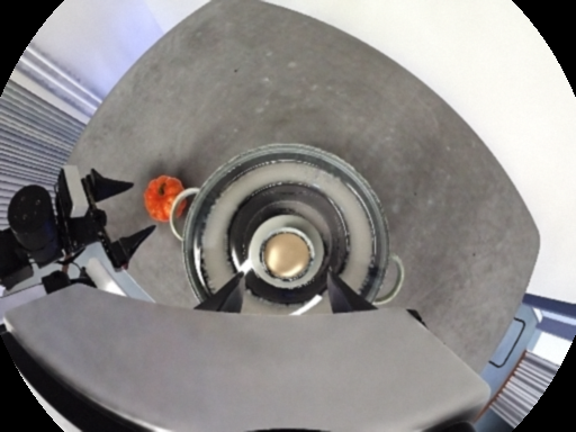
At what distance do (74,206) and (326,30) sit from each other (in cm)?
61.1

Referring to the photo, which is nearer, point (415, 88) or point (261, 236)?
point (261, 236)

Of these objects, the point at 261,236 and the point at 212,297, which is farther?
the point at 261,236

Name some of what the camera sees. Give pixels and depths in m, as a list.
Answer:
- green electric pot (173, 212): 0.243 m

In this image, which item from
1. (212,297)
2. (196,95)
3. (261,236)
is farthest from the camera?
(196,95)

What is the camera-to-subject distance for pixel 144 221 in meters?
0.364

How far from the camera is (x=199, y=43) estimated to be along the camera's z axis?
15.42 inches

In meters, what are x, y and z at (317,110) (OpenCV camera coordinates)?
(0.057, -0.202, 0.377)

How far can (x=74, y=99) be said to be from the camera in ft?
1.986

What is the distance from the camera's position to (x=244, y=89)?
380 mm

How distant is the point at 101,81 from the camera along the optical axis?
69.7 centimetres

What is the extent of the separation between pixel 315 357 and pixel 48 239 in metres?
0.291

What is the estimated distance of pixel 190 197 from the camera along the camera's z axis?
0.367m

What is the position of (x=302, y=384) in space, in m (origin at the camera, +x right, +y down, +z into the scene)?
(0.001, 0.015, 0.015)

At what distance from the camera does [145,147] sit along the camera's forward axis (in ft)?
1.226

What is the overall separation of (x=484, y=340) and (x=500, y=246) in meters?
0.265

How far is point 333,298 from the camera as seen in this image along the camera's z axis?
139 mm

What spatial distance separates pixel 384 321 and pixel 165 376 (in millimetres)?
27
